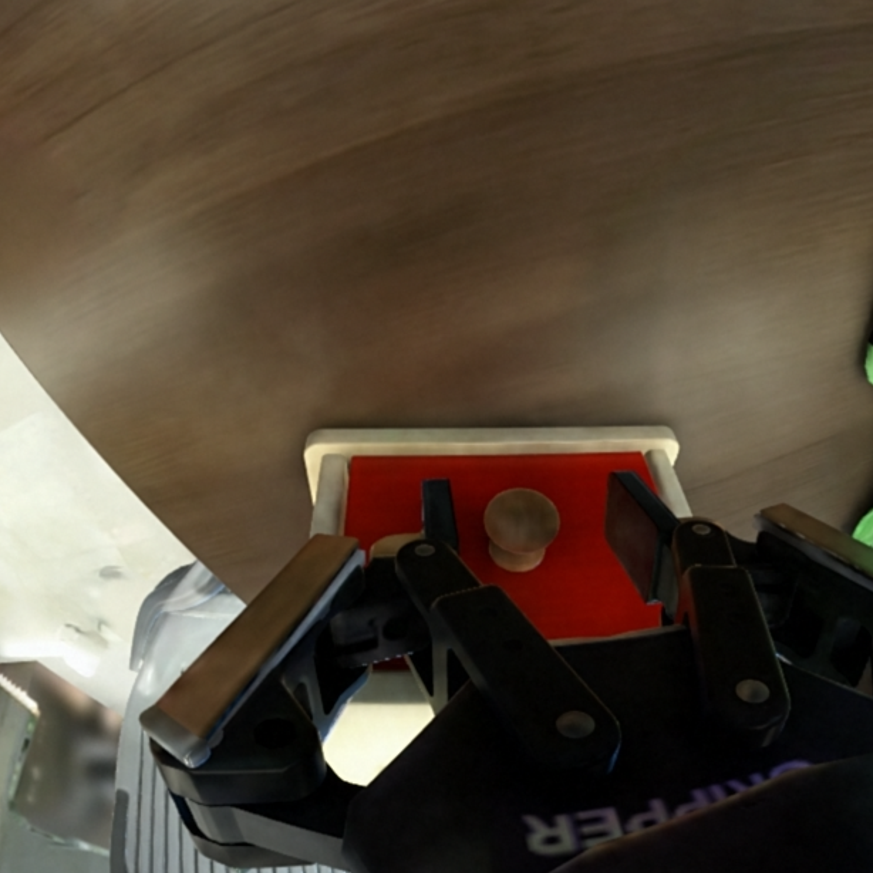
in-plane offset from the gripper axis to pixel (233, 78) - 3 in to the left, then 5 in up
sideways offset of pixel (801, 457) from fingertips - 6 in to the right
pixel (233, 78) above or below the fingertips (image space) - above
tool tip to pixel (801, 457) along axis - 3 in
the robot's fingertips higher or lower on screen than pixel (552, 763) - higher
